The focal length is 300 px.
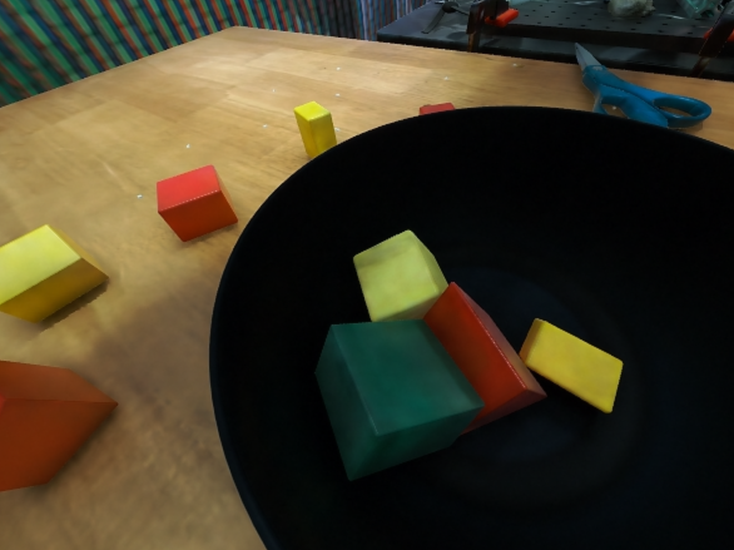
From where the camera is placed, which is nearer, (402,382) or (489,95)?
(402,382)

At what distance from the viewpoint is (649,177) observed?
0.115 m

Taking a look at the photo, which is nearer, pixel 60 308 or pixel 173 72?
pixel 60 308

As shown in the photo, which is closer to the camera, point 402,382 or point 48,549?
point 402,382

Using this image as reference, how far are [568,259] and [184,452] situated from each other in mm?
189

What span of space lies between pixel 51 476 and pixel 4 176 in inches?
12.88

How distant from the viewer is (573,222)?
0.140 metres

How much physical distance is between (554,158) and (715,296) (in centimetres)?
7.8

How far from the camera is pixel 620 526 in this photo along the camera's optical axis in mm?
81

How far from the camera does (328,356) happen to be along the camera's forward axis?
0.098 m

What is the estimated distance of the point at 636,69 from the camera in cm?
30.7

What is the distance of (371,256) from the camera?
0.127m

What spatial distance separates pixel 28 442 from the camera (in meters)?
0.110

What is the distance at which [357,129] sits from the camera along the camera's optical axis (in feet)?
0.900

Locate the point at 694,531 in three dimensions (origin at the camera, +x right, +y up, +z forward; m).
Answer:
(0.083, -0.065, 0.072)

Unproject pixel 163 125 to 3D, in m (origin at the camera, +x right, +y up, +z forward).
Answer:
(-0.216, 0.159, 0.327)

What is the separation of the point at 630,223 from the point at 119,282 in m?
0.270

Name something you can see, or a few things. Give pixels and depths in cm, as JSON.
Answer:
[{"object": "green block", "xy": [418, 399], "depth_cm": 8.3}, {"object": "blue scissors", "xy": [640, 105], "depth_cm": 22.8}, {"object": "red block", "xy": [485, 343], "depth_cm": 9.0}, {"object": "pale yellow block", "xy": [411, 276], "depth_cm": 11.5}]
